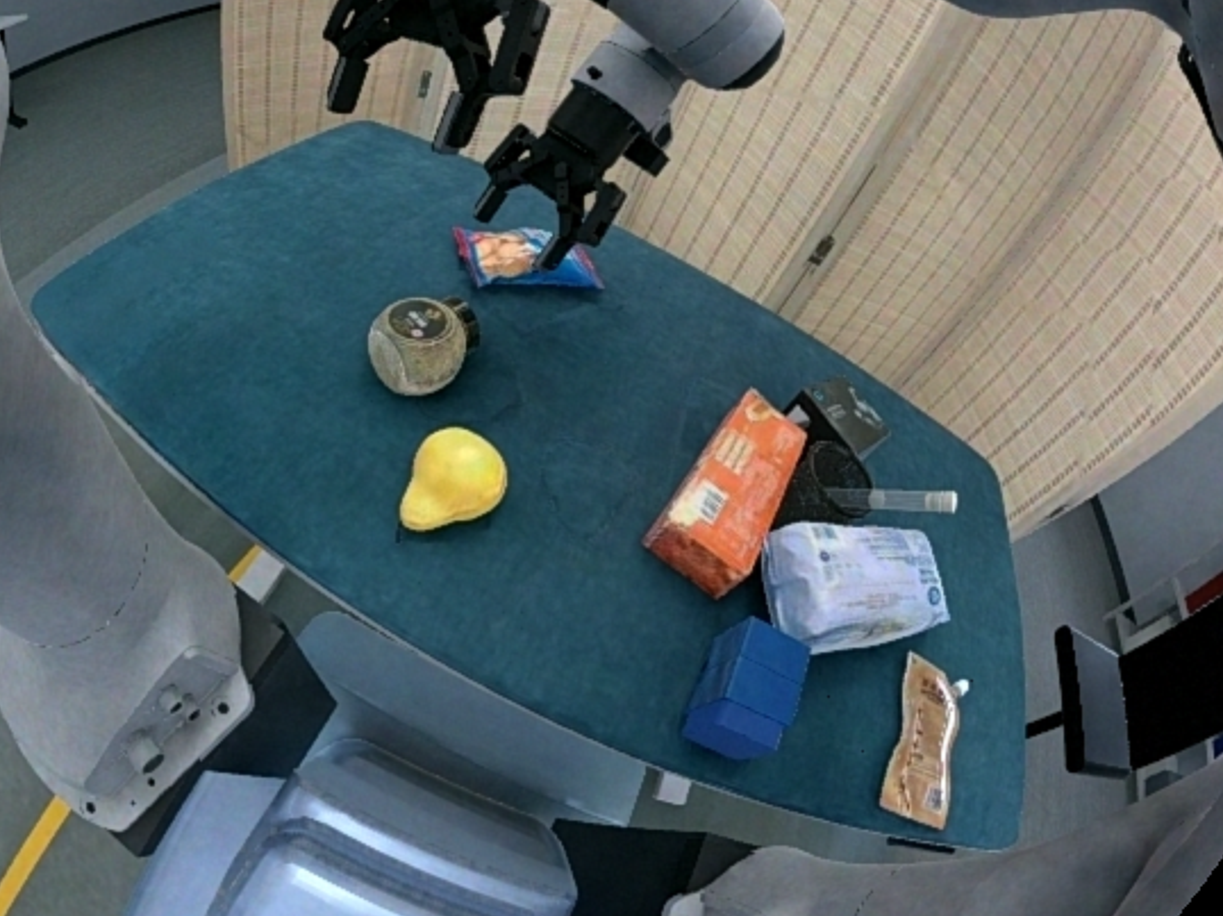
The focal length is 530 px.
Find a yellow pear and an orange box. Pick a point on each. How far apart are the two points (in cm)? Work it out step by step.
Yellow pear: pixel (467, 464), depth ≈ 38.6 cm
Orange box: pixel (696, 526), depth ≈ 43.8 cm
Offset across the image ≈ 19.0 cm
Depth offset = 43.8 − 38.6 = 5.2 cm
Total distance = √(offset across the image² + depth offset²) = √(19.0² + 5.2²) = 19.7 cm
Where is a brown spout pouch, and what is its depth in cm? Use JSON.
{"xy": [919, 778], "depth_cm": 36.7}
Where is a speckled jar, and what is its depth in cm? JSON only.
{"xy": [428, 346], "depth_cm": 45.4}
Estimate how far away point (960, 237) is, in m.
0.786
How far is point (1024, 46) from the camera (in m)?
0.471
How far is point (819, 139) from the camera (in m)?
0.704
